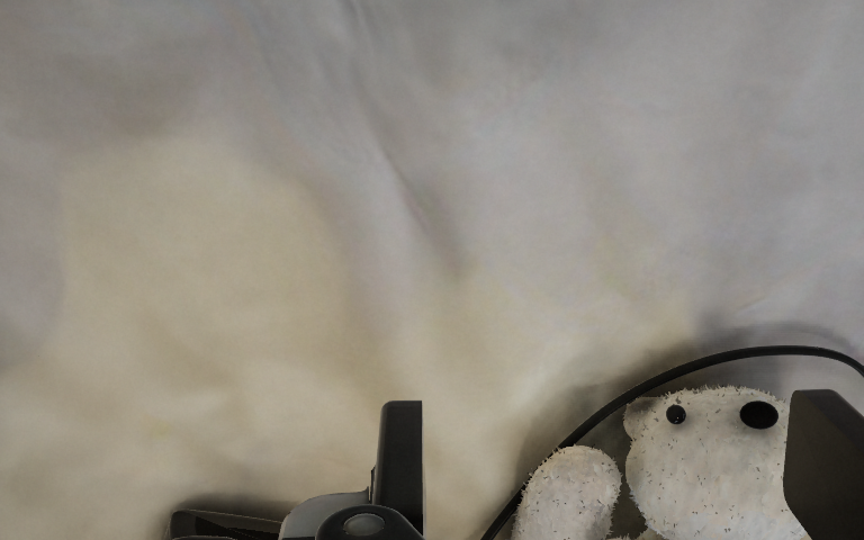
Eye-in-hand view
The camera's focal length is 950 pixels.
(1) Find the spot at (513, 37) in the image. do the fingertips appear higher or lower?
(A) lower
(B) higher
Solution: A
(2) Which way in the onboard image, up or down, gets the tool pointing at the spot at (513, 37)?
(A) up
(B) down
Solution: A
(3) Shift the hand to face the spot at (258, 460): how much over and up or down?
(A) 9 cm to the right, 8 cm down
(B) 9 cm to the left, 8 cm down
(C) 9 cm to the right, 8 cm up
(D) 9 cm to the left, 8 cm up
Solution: B
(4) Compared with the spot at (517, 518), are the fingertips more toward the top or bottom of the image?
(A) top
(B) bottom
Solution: A
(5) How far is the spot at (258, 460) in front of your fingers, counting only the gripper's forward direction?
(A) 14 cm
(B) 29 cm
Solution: A
